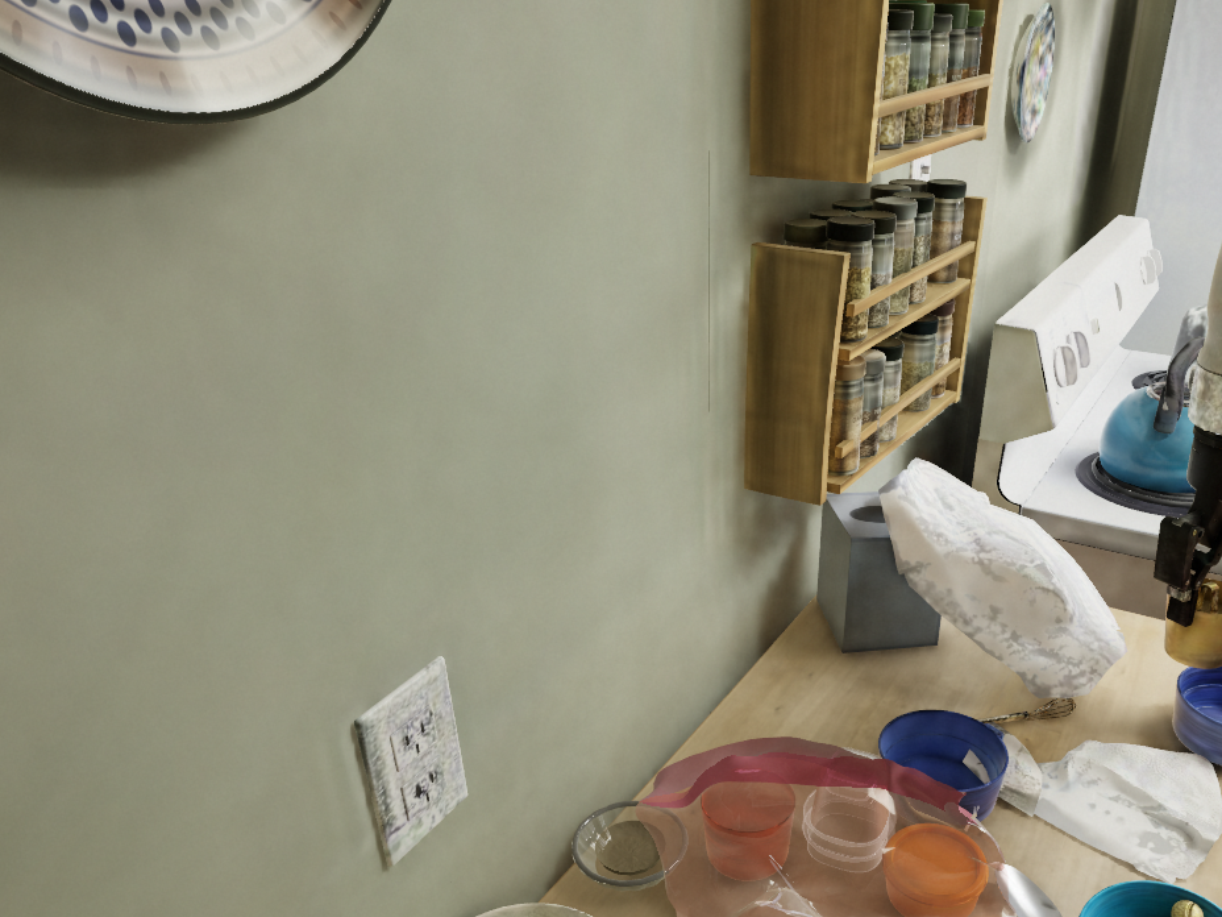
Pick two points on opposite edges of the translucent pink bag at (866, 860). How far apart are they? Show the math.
Actual span ≈ 24.7 cm
Edges: (665, 882), (999, 846)
Apparent span = √((999 − 665)² + (882 − 846)²) = 336 px
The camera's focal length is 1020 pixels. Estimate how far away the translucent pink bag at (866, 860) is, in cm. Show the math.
Distance from the camera = focal length × actual span / apparent span = 1020 × 24.7 / 336 = 75.0 cm
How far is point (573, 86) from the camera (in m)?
0.613
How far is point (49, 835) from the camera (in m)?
0.420
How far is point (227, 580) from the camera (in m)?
0.470
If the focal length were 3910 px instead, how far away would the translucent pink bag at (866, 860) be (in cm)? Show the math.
Distance from the camera = focal length × actual span / apparent span = 3910 × 24.7 / 336 = 287.4 cm
